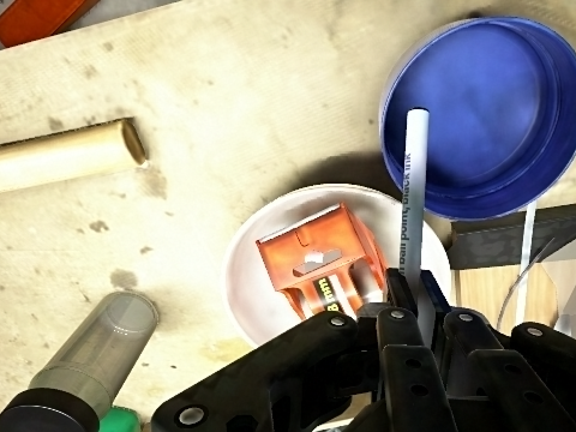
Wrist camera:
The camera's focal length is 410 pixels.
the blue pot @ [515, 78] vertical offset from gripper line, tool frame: up by 8.8 cm
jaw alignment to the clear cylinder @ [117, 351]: left by 17.2 cm / down by 8.2 cm
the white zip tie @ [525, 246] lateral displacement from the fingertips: right by 10.0 cm
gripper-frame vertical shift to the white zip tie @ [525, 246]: down by 2.0 cm
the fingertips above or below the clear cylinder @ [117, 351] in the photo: above
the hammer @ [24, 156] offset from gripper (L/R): left by 21.7 cm
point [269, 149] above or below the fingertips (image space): above
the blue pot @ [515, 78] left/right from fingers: right by 8.0 cm
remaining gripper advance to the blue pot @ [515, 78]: 10.5 cm
